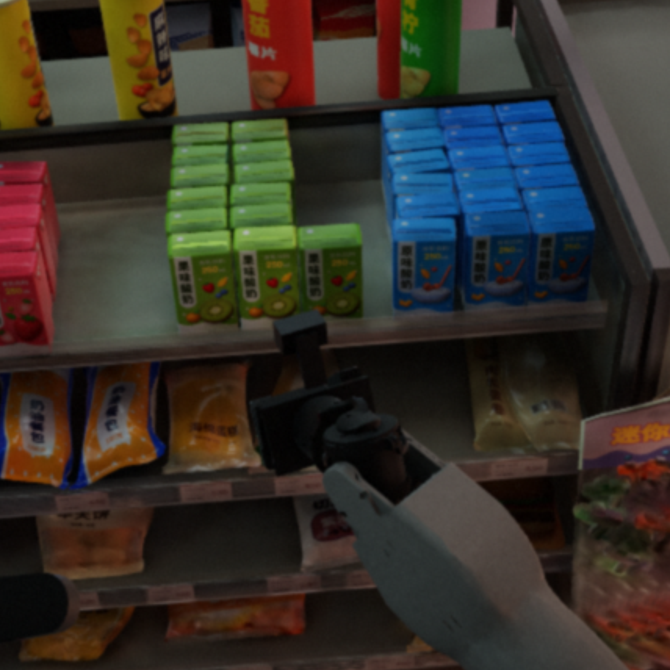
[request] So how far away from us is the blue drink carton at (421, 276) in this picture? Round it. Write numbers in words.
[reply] One hundred thirty-nine centimetres
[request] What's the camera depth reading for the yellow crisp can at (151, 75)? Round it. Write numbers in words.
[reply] One hundred fifty-five centimetres
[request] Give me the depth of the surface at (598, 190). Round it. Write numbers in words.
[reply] One hundred forty-three centimetres
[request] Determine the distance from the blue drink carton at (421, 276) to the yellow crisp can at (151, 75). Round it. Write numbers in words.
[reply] Forty-two centimetres
